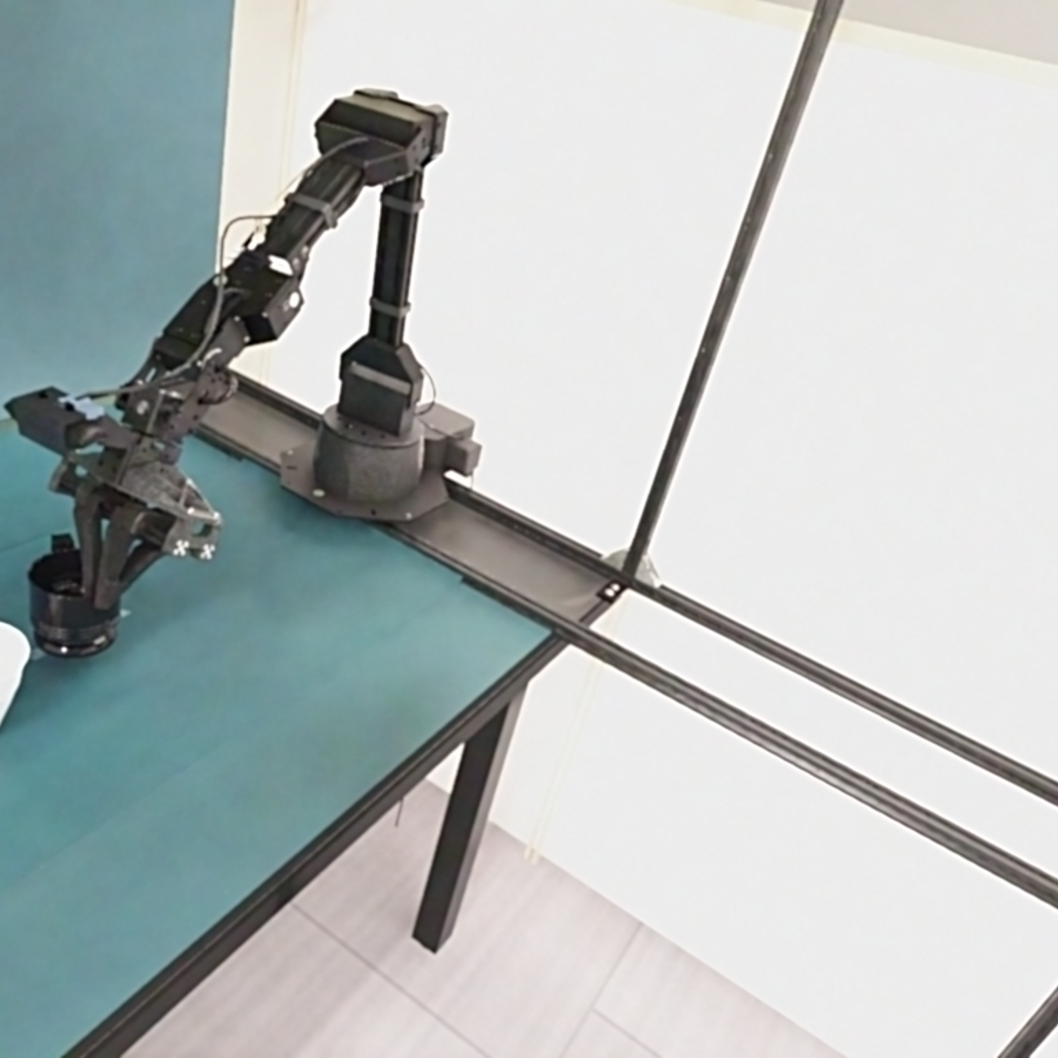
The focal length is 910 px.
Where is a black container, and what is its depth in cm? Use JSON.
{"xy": [59, 606], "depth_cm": 73.6}
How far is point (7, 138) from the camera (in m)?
1.00
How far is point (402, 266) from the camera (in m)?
0.98
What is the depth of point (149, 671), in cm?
81.2
